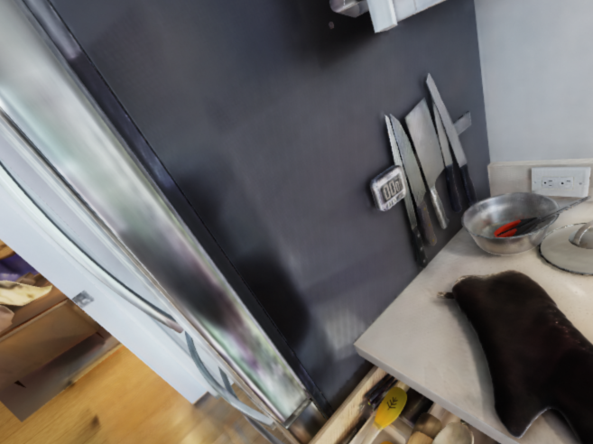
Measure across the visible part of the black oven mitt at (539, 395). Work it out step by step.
True span ≈ 17.9 cm
Edge pixels: (506, 429), (592, 343)
Apparent span = √((592 - 506)² + (429 - 343)²) = 122 px
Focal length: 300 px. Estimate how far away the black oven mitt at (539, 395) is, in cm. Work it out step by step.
Distance from the camera = focal length × true span / apparent span = 300 × 17.9 / 122 = 44.0 cm
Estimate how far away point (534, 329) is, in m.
0.493
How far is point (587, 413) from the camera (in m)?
0.379
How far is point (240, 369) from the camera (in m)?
0.518
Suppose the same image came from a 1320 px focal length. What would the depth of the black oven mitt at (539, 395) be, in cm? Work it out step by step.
Distance from the camera = focal length × true span / apparent span = 1320 × 17.9 / 122 = 193.7 cm
